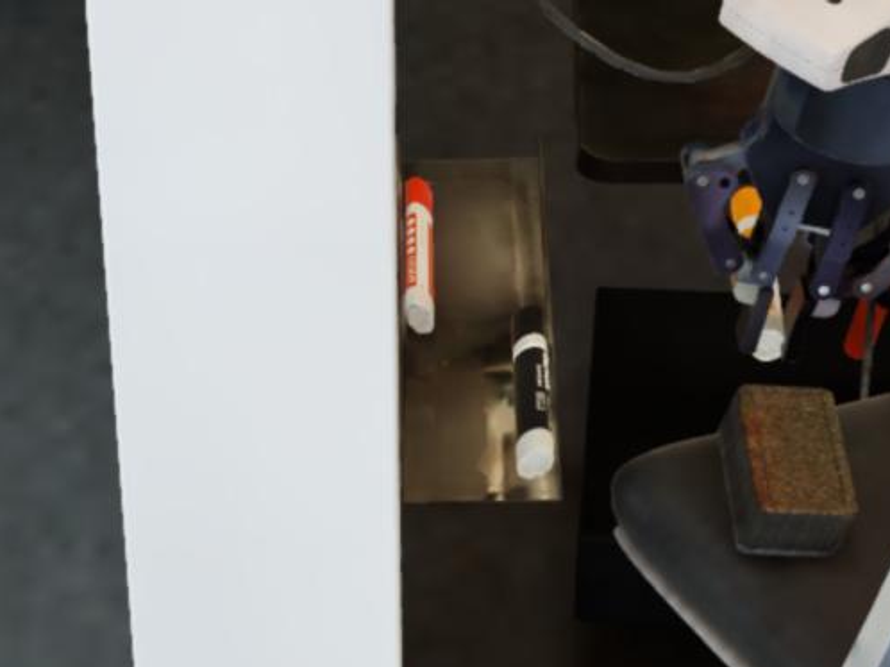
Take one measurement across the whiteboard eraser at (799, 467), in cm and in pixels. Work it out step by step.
Real size ≈ 6.6 cm
Endpoints: (725, 480), (847, 460)
Size in the image = sqrt((847 - 725)^2 + (480 - 460)^2) = 124 px
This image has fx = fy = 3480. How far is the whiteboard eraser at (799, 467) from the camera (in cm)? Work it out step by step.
Depth = focal length * real size / size in the image = 3480 * 6.6 / 124 = 185.2 cm
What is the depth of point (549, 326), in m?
1.711
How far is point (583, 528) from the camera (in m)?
2.743
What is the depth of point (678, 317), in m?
2.977
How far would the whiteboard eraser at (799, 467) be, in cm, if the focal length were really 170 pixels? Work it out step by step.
Depth = focal length * real size / size in the image = 170 * 6.6 / 124 = 9.0 cm
